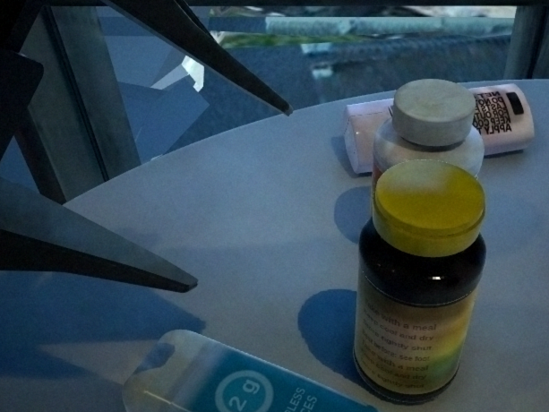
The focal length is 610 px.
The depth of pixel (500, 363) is 29.0 cm.
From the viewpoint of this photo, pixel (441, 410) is 27.4 cm away.
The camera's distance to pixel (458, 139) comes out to 28.9 cm.
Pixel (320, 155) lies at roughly 42.0 cm from the camera.
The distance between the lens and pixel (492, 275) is 33.1 cm.
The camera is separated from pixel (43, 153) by 127.5 cm.
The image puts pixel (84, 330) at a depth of 31.9 cm.
